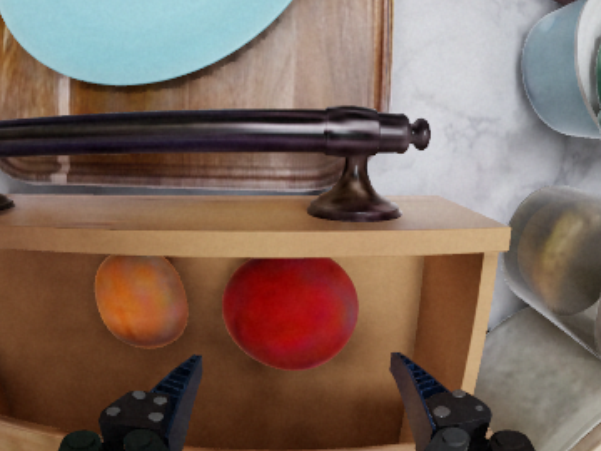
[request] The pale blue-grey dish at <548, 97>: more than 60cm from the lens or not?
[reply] No.
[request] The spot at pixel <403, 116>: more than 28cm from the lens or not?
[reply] No.
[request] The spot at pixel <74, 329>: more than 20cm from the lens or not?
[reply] Yes.
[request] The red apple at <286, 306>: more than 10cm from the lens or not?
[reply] Yes.
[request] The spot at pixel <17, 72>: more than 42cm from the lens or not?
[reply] No.
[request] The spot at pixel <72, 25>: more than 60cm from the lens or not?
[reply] No.
